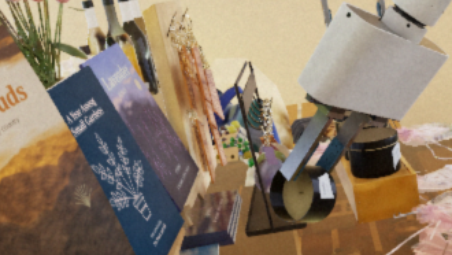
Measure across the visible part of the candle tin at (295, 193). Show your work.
Actual span ≈ 7.7 cm
Endpoints: (269, 193), (336, 193)
Span in the image = 336 - 269 = 67 px
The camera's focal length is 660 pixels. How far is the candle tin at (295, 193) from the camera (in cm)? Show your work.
Depth = focal length × actual span / span in the image = 660 × 7.7 / 67 = 75.9 cm
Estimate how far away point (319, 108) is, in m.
0.663
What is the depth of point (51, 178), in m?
0.536
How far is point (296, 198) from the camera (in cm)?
74.3
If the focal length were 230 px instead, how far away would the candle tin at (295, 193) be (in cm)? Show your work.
Depth = focal length × actual span / span in the image = 230 × 7.7 / 67 = 26.4 cm
